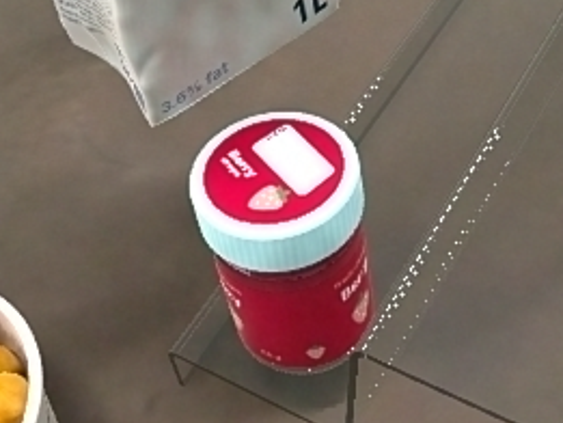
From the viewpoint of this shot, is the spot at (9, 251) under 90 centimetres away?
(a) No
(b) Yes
(b)
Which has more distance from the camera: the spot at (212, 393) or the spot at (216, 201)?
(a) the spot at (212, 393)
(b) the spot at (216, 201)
(a)
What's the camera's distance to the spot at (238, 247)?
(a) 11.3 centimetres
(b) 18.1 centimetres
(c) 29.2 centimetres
(c)
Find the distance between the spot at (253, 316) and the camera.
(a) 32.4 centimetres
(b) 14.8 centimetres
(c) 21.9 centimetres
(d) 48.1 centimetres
(a)
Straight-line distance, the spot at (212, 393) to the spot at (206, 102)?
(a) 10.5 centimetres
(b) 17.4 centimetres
(b)
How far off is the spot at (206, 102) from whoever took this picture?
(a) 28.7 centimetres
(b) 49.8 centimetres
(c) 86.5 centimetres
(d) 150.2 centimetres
(b)
